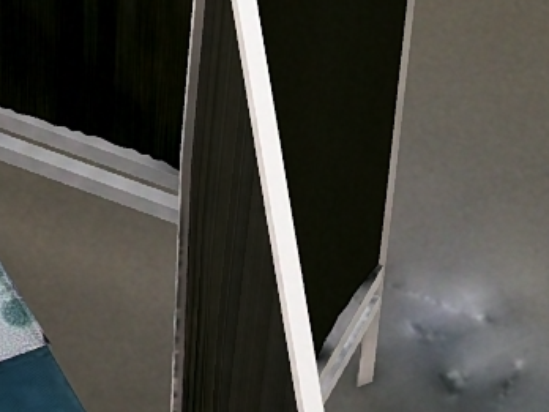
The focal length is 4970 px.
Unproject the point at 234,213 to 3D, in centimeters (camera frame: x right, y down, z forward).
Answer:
(-3.1, 0.6, 379.3)

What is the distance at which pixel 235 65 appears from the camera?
12.104 ft

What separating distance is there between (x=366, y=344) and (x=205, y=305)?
113.7 cm

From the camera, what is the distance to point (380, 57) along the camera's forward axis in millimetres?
4645

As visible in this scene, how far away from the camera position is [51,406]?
14.449ft

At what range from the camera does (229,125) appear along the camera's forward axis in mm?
3764

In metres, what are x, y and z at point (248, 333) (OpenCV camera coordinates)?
(-0.019, 0.095, 3.713)

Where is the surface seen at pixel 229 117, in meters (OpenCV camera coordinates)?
(-0.034, -0.067, 3.757)

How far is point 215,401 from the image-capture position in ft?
13.34

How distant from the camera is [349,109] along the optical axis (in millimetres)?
4622

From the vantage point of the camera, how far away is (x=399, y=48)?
4686 mm

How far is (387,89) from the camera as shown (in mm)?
4725

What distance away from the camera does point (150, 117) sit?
5.04m
